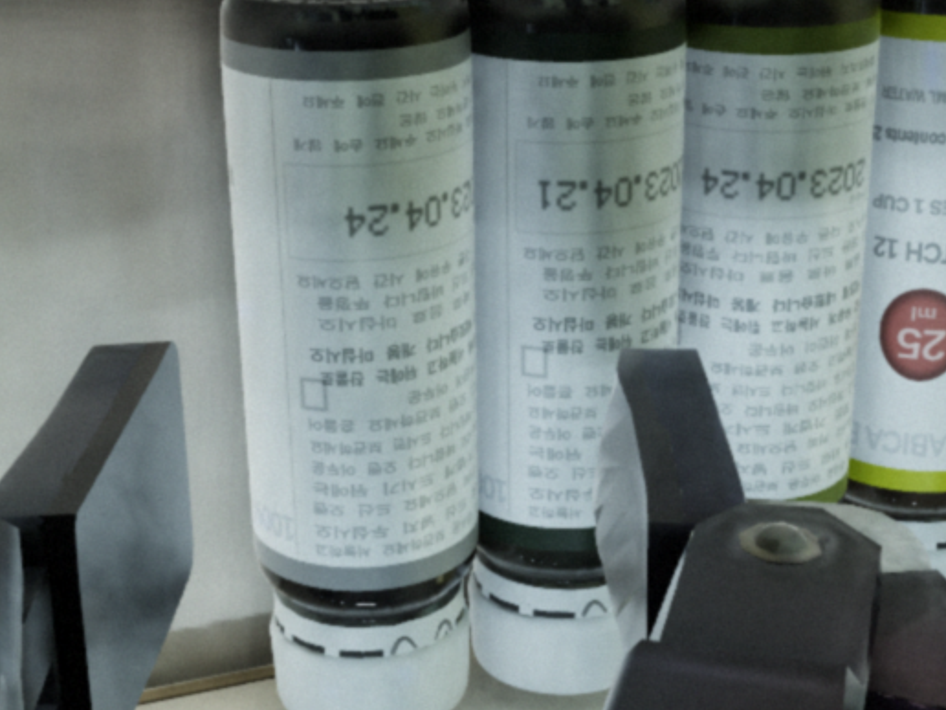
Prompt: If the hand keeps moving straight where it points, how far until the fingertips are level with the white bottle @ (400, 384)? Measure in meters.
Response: 0.019 m.

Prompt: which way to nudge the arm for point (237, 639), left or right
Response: Left.

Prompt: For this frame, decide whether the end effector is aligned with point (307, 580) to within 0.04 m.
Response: Yes.

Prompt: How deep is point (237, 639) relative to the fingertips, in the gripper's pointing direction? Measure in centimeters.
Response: 3.8 cm.

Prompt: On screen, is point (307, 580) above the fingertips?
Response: No.

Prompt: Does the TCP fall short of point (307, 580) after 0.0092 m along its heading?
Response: Yes.

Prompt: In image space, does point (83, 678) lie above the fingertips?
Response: No.

